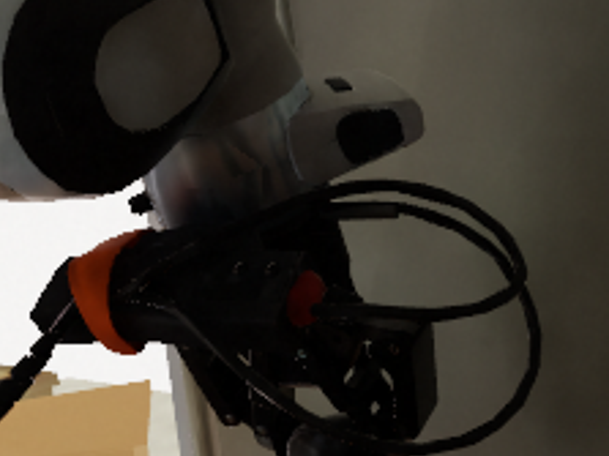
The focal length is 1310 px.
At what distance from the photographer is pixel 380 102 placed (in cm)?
58.9

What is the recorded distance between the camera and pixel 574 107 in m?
0.689

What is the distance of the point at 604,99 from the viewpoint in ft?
2.214

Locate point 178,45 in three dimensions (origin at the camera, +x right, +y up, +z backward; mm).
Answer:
(-48, 70, -501)

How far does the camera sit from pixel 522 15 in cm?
70.2

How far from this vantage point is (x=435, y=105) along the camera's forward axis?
756 mm

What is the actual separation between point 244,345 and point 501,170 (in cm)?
25.4

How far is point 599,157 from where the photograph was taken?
26.90 inches

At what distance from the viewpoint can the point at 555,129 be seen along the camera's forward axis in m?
0.700

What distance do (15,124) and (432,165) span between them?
348 mm

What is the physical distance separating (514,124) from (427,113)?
0.205 ft

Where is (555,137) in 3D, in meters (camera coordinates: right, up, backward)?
(0.134, 0.048, -0.701)

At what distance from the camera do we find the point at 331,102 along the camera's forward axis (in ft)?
1.933

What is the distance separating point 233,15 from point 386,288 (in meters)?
0.303

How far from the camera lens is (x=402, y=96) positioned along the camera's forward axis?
0.596 m

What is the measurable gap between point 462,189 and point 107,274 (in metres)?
0.266

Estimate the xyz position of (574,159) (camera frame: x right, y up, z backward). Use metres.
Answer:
(0.143, 0.036, -0.694)
